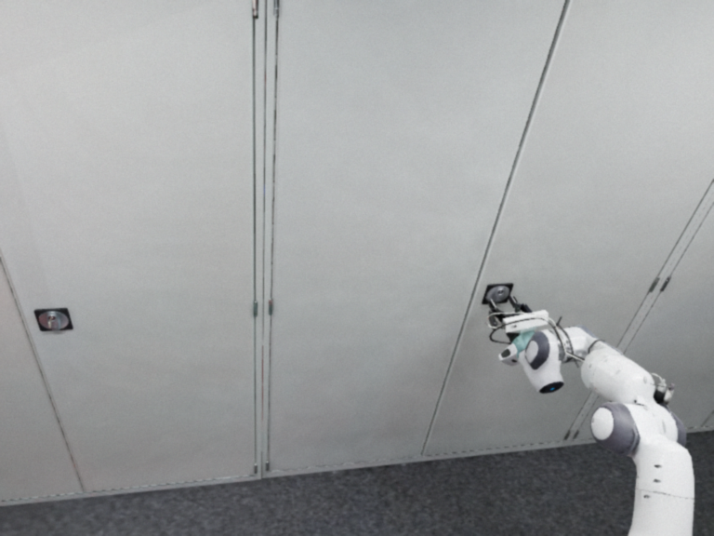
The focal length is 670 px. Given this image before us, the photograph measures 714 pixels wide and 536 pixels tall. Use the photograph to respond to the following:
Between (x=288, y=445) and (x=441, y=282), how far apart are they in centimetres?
93.9

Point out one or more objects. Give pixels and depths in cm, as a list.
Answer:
- cabinet door (402, 180): 171.8 cm

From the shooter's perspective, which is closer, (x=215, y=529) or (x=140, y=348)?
(x=140, y=348)

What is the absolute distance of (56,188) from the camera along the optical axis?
155.4 centimetres

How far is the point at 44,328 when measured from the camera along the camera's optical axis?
1855mm

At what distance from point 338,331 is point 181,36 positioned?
104.0 cm

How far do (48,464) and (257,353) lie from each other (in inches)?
35.24

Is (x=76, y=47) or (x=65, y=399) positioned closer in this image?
(x=76, y=47)

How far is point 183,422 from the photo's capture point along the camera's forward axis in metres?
2.28

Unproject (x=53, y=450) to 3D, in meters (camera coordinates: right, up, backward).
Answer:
(-1.031, -0.620, -2.267)

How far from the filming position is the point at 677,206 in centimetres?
196.4

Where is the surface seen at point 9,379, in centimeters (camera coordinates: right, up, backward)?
(-103.0, -33.0, -198.1)

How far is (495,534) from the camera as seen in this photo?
8.427 feet

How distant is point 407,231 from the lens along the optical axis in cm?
184.5

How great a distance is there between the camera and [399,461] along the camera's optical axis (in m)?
2.73

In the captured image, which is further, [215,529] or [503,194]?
[215,529]

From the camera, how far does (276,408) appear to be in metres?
2.32

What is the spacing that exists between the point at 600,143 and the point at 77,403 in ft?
5.69
